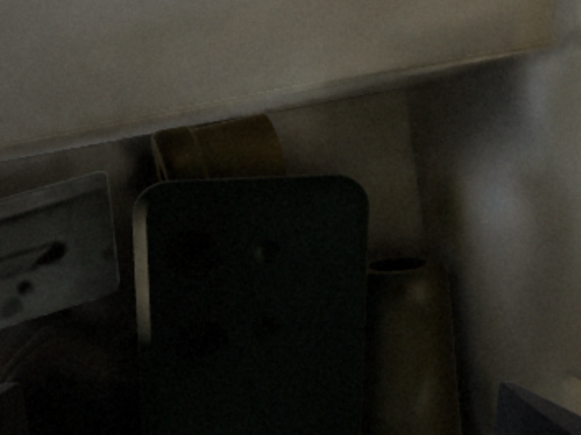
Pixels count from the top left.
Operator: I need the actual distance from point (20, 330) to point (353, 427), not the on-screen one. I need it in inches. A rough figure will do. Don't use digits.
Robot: Five inches.
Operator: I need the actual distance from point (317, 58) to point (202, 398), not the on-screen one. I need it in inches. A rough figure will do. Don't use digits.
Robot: Six inches.
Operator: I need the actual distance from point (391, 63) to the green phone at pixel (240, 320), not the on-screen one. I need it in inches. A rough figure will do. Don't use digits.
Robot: Five inches.
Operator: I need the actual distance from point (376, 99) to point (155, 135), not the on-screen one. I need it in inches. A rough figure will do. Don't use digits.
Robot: Four inches.
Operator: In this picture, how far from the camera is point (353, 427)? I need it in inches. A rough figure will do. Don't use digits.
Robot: Twelve inches.
